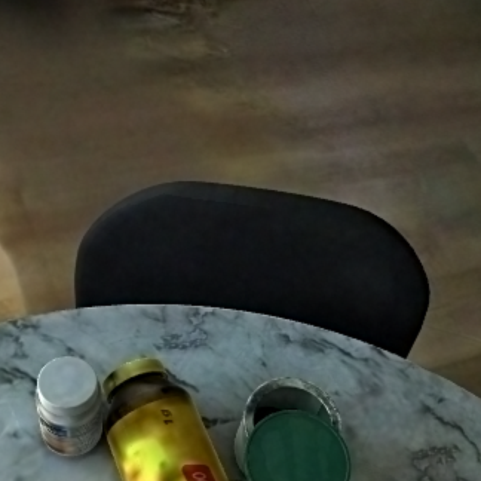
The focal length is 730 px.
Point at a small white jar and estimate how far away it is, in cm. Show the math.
Pixel: (61, 431)
Edges: (40, 424), (102, 416)
Apparent size = sqrt((102 - 40)**2 + (424 - 416)**2) = 63 px
Physical size ~ 4.9 cm
Depth = focal length * physical size / apparent size = 730 * 4.9 / 63 = 56.8 cm
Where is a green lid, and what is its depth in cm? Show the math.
Pixel: (308, 450)
Edges: (243, 463), (350, 463)
Apparent size = 350 - 243 = 107 px
Physical size ~ 8.9 cm
Depth = focal length * physical size / apparent size = 730 * 8.9 / 107 = 60.7 cm
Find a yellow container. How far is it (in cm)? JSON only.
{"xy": [184, 469], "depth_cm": 56.3}
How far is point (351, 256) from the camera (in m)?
0.785
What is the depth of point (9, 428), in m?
0.638
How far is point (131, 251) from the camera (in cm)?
78.9
